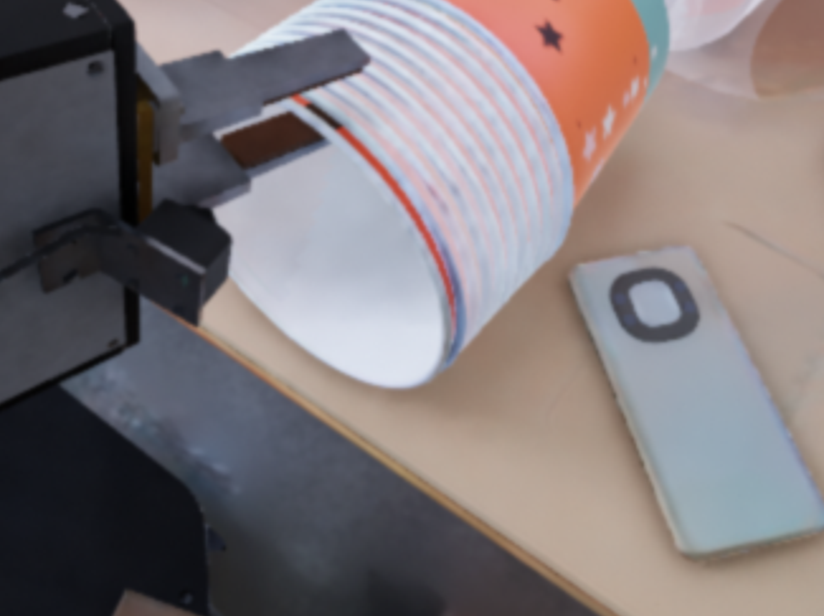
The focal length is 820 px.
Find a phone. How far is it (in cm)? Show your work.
Position in the image: (746, 449)
Edge pixels: (638, 251), (759, 547)
Apparent size = √((759 − 638)² + (547 − 251)²) = 320 px
Actual size ≈ 16.0 cm
Depth = focal length × actual size / apparent size = 820 × 16.0 / 320 = 41.0 cm
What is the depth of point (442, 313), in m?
0.314
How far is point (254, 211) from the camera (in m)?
0.436
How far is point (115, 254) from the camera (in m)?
0.232
